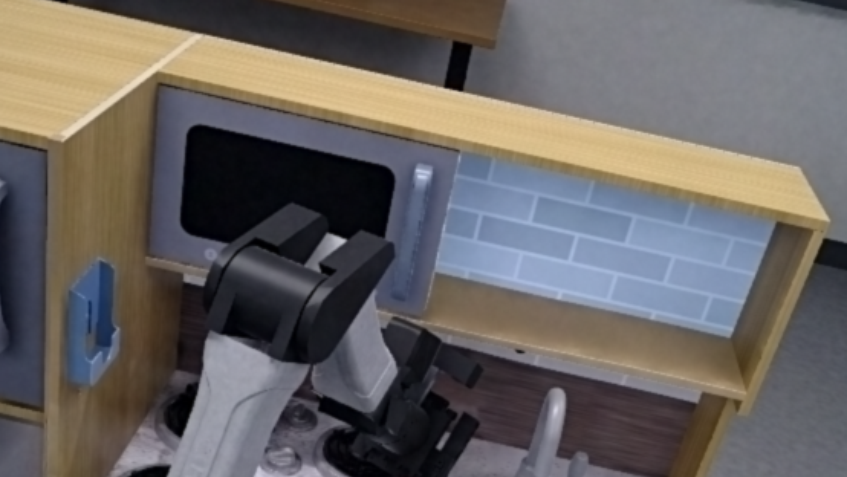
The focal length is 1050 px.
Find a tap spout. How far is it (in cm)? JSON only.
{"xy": [543, 453], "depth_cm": 113.6}
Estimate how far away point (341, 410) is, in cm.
99.4
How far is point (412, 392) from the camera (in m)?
1.114
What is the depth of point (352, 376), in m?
0.900
